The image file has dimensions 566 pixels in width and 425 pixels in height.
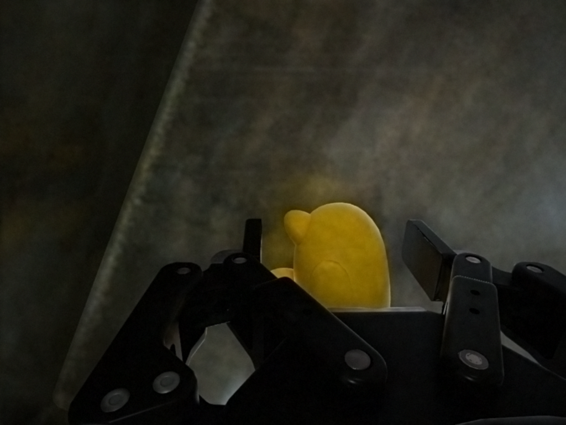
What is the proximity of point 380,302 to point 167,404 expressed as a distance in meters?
0.093

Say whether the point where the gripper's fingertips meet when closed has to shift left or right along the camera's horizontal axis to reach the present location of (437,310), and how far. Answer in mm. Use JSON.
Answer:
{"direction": "right", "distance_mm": 64}

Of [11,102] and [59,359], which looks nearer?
[11,102]

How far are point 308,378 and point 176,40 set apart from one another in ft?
0.475

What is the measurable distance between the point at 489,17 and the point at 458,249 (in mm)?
119

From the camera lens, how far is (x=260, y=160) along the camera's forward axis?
0.571 ft

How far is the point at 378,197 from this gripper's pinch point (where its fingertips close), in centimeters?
3.3

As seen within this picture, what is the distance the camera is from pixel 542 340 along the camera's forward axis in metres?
0.116

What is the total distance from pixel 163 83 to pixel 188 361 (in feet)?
0.390

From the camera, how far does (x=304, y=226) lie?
14.5 centimetres

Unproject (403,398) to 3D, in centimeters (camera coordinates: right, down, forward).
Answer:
(2.5, 3.9, 7.1)

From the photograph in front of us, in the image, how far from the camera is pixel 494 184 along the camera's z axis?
183 mm

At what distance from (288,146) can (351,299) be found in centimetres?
8.3

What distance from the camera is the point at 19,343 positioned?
0.407 feet

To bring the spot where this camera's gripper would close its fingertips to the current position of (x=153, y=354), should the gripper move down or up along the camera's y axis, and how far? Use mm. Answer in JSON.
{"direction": "down", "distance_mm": 23}

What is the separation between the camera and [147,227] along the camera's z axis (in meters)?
0.177

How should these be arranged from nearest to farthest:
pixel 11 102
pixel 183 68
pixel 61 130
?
pixel 11 102 → pixel 61 130 → pixel 183 68

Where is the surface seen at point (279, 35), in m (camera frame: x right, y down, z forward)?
(-0.001, -0.086, 0.164)

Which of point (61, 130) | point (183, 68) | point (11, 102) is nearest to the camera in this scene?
point (11, 102)

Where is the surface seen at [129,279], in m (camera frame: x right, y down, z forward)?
(-0.082, 0.036, 0.181)

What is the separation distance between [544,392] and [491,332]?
14 mm

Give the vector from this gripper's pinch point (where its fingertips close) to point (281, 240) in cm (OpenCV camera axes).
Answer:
(-2.5, 0.6, 0.9)

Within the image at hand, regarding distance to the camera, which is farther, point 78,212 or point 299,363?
point 78,212

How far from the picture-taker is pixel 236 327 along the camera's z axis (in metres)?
0.119

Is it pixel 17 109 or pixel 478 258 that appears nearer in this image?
pixel 17 109

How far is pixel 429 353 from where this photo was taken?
8.3 centimetres

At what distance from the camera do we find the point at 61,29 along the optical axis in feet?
0.266
